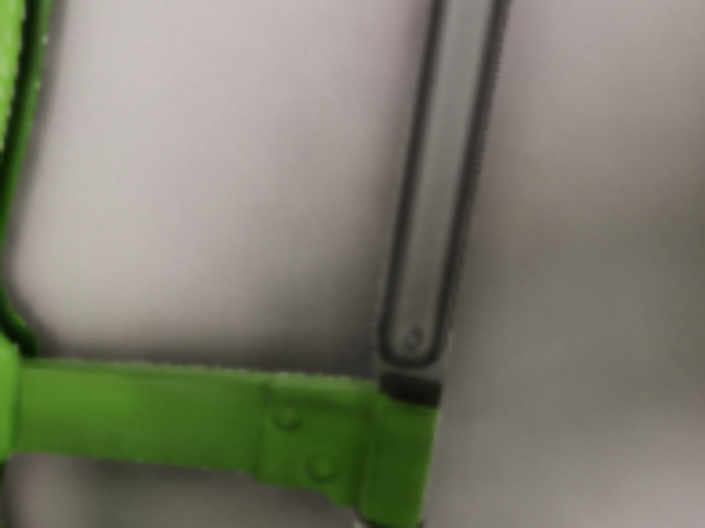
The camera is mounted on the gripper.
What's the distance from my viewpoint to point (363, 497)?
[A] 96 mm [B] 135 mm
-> A
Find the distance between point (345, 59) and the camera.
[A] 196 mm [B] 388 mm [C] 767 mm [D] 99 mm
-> D
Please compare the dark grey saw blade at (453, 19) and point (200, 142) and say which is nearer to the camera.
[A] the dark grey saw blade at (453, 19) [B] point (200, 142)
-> A
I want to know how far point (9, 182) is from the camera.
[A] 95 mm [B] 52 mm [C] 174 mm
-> A
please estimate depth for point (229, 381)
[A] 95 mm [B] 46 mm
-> A
